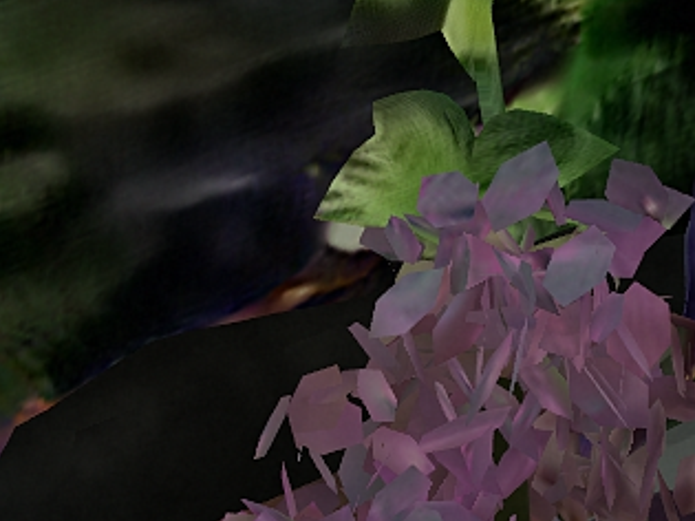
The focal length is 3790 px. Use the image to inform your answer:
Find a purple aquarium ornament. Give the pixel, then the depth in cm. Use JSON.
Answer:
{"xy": [537, 391], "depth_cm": 42.5}

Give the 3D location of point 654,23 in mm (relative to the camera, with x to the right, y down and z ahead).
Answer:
(42, -32, 522)

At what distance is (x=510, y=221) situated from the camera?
1.382 ft

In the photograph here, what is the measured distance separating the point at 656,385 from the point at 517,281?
37 millimetres

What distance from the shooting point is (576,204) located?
1.365ft

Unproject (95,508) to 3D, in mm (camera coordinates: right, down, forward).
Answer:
(-33, 33, 500)

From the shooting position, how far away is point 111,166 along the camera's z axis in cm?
49.7

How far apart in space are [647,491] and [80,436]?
0.093m

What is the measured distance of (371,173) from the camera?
0.450m

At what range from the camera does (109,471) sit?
0.500 metres

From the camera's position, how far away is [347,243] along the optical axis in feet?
1.683

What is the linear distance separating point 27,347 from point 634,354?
0.112 meters

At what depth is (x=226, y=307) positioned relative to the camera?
0.509m

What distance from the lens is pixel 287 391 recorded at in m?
0.511
